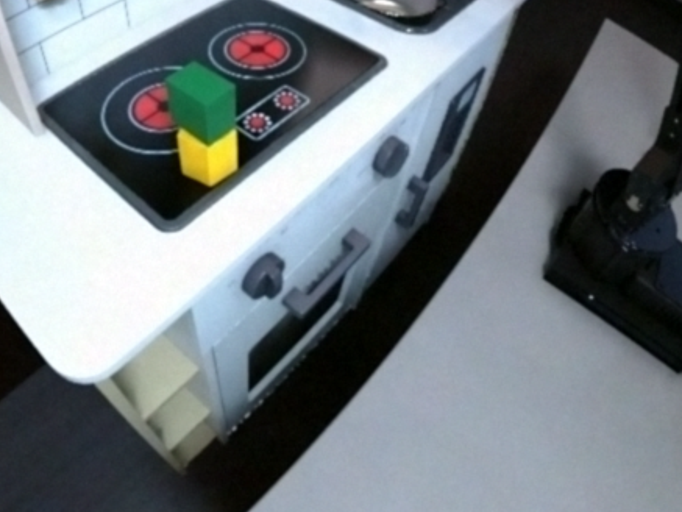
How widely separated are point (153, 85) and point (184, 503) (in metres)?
0.629

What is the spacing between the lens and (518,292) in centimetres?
48.1

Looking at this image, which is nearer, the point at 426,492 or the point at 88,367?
the point at 88,367

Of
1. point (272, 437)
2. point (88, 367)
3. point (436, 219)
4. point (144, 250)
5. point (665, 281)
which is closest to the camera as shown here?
point (88, 367)

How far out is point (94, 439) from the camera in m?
0.730

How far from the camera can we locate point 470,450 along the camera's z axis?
0.393 meters

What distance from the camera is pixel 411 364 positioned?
16.78 inches

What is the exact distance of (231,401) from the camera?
60.8cm

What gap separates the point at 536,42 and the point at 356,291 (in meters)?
1.245

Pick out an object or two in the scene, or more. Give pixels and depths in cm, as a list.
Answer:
- oven door (311, 312): 70.5 cm
- yellow block (211, 169): 33.0 cm
- green block (194, 105): 28.8 cm

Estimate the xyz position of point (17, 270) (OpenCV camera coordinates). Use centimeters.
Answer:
(-21.2, 1.5, 28.8)

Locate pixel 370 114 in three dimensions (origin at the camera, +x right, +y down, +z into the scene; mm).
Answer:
(27, -117, 413)

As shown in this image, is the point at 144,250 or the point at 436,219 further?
the point at 436,219

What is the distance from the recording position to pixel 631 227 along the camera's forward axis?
0.413 m

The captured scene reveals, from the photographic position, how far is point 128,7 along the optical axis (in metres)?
0.421

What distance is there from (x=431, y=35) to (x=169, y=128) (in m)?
0.297

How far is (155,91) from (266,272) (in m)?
0.181

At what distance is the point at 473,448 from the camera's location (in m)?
0.394
